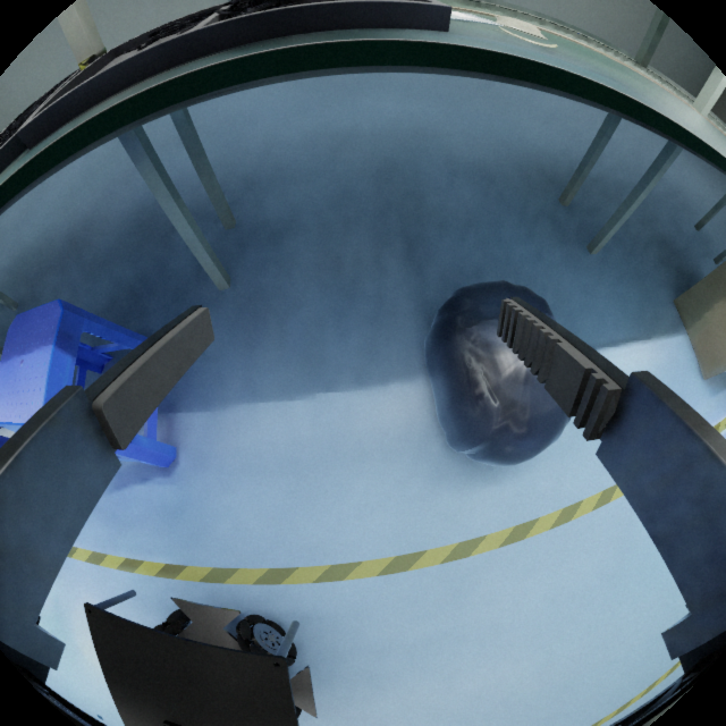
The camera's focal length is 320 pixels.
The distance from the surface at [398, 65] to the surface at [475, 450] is 72 cm.
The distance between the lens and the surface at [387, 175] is 114 cm.
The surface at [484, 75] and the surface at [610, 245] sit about 134 cm from each other.
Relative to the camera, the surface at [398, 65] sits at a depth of 19 cm.
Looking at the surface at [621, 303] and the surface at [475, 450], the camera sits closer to the surface at [475, 450].
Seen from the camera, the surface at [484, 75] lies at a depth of 21 cm.
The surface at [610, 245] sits 106 cm from the camera.
